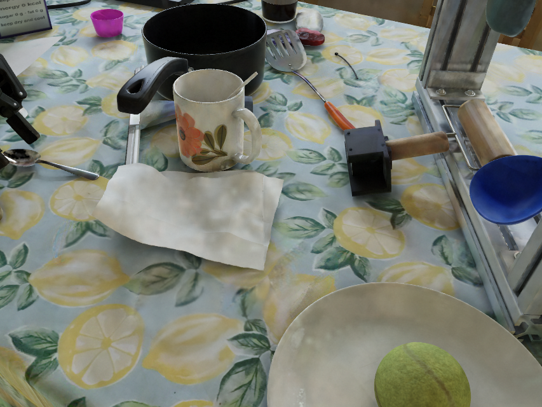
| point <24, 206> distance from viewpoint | 53.8 centimetres |
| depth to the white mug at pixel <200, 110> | 53.5 centimetres |
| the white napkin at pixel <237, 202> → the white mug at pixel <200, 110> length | 11.1 centimetres |
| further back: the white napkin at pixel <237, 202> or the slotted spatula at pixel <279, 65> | the slotted spatula |
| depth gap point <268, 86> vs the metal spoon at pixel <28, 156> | 16.6 centimetres |
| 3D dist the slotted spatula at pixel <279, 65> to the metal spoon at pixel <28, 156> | 41.9 centimetres |
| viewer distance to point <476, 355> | 40.6 centimetres |
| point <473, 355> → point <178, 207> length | 32.2 centimetres |
